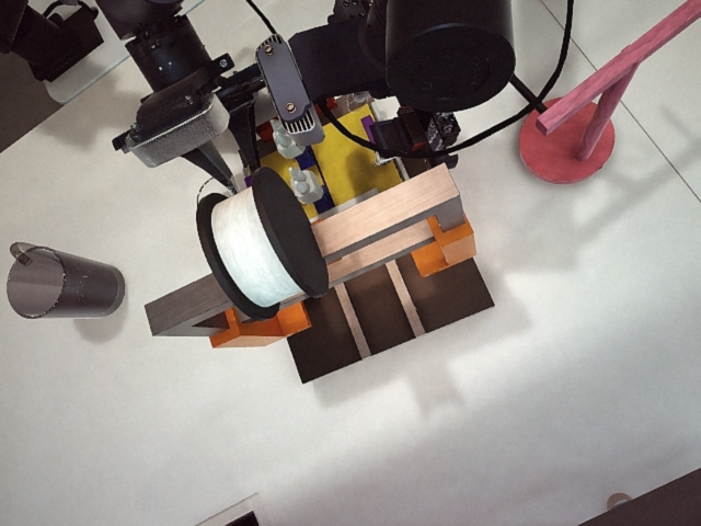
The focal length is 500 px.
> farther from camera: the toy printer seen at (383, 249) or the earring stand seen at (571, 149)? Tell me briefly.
the earring stand
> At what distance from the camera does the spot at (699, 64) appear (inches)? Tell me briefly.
Around 18.0 inches.
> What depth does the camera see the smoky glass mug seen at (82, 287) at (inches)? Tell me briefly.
Roughly 20.5 inches from the viewpoint.
